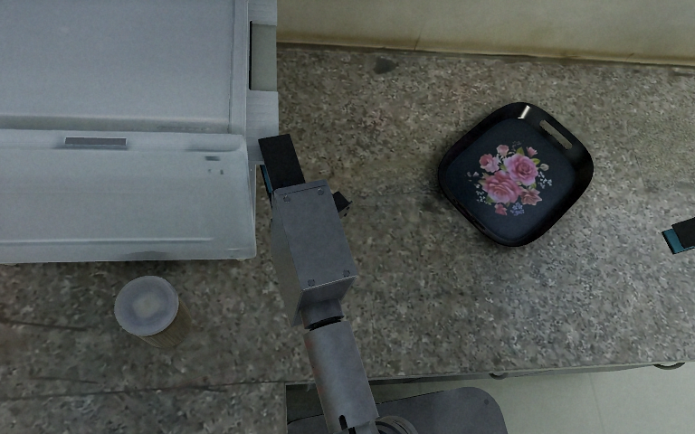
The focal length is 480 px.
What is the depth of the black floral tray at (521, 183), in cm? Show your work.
Actual size ≈ 21.4 cm
Edge pixels: (471, 128), (560, 217)
Apparent size = √((560 − 471)² + (217 − 128)²) = 126 px
Distance = focal length × actual size / apparent size = 480 × 21.4 / 126 = 81.5 cm
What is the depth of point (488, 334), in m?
0.718
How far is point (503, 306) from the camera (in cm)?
73.9
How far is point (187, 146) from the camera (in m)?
0.398
